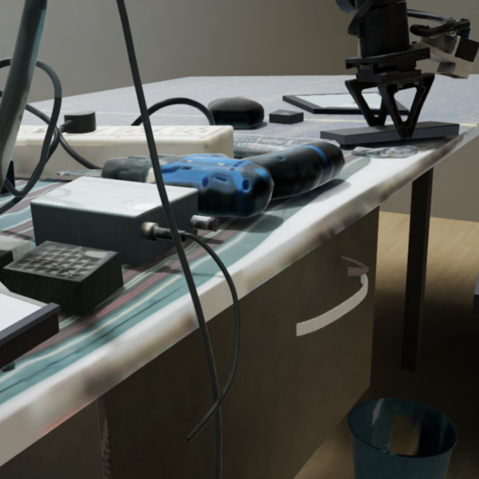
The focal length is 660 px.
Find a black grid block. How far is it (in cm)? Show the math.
Location: (49, 262)
Edge pixels: (2, 268), (119, 287)
Apparent span = √((119 - 2)² + (287 - 268)²) = 119 px
Physical span ≈ 7.2 cm
Depth = focal length × physical span / apparent span = 660 × 7.2 / 119 = 39.9 cm
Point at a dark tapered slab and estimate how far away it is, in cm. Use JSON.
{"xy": [364, 137], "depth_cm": 80.1}
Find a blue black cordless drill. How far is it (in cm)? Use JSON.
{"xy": [222, 196], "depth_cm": 52.2}
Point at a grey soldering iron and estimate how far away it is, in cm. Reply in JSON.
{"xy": [6, 139], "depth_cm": 41.5}
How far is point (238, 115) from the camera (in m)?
0.997
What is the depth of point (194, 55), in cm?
215.1
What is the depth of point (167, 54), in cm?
203.6
